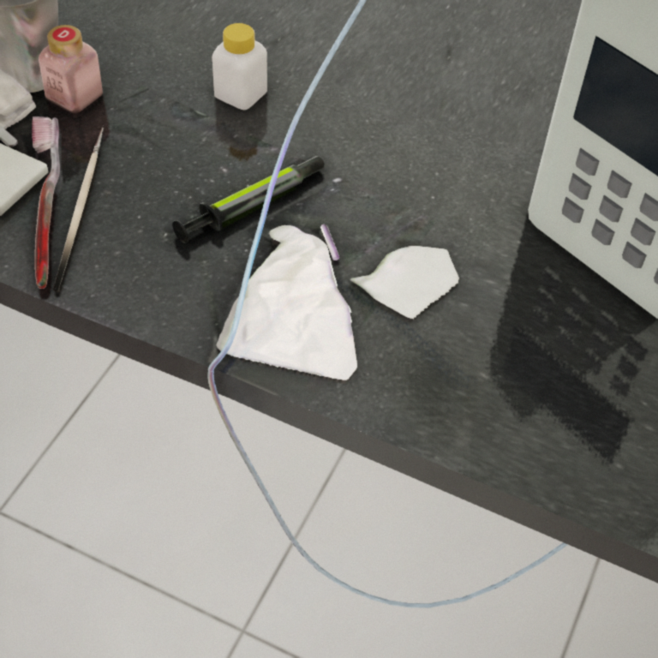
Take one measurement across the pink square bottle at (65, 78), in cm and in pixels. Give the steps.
Physical size ≈ 4.9 cm
Edge pixels: (43, 82), (100, 73)
Apparent size = √((100 - 43)² + (82 - 73)²) = 58 px
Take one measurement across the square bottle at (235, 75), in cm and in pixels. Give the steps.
Physical size ≈ 4.7 cm
Edge pixels: (213, 76), (267, 74)
Apparent size = √((267 - 213)² + (76 - 74)²) = 54 px
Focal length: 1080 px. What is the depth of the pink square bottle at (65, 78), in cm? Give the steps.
Depth = focal length × physical size / apparent size = 1080 × 4.9 / 58 = 91.2 cm
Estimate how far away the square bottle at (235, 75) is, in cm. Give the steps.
Depth = focal length × physical size / apparent size = 1080 × 4.7 / 54 = 94.0 cm
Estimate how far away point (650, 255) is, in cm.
78.9
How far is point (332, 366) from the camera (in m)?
0.78
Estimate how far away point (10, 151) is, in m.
0.89
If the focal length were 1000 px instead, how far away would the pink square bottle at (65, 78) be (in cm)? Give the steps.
Depth = focal length × physical size / apparent size = 1000 × 4.9 / 58 = 84.5 cm
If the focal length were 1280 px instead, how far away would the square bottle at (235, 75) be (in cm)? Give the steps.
Depth = focal length × physical size / apparent size = 1280 × 4.7 / 54 = 111.4 cm
